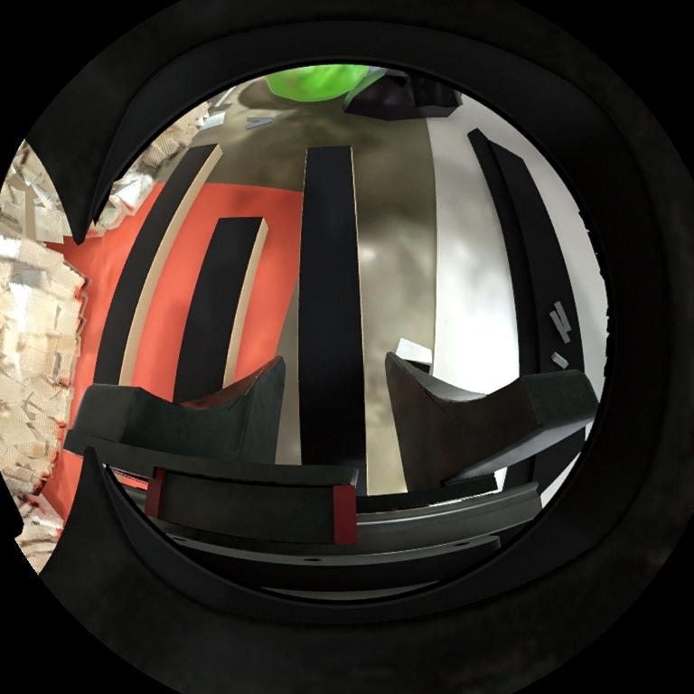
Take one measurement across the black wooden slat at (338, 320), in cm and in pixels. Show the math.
Actual size ≈ 4.0 cm
Edge pixels: (297, 322), (362, 320)
Size in pixels = √((362 − 297)² + (322 − 320)²) = 65 px
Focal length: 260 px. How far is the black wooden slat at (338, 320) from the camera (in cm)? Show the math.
Depth = focal length × actual size / size in pixels = 260 × 4.0 / 65 = 16.0 cm
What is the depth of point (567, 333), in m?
0.162
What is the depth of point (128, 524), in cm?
0.9
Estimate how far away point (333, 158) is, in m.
0.184
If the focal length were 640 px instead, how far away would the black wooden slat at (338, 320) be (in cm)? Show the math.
Depth = focal length × actual size / size in pixels = 640 × 4.0 / 65 = 39.4 cm
